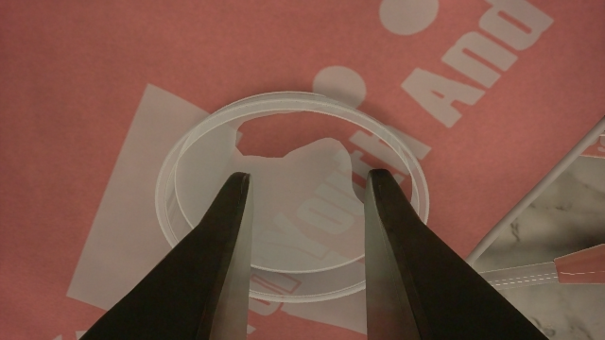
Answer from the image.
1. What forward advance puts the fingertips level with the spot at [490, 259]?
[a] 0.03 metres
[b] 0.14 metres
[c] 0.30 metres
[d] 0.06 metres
[d]
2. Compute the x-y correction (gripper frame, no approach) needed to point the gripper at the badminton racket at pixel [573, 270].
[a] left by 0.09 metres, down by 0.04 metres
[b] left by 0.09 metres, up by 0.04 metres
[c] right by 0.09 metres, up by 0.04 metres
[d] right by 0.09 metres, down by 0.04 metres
[d]
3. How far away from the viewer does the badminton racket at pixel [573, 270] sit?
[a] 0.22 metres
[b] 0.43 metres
[a]
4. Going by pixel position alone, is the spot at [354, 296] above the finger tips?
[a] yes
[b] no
[b]
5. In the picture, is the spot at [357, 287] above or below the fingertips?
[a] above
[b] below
[b]
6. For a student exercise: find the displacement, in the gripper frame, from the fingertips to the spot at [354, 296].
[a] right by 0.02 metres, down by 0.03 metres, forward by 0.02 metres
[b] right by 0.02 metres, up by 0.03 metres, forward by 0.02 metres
[a]
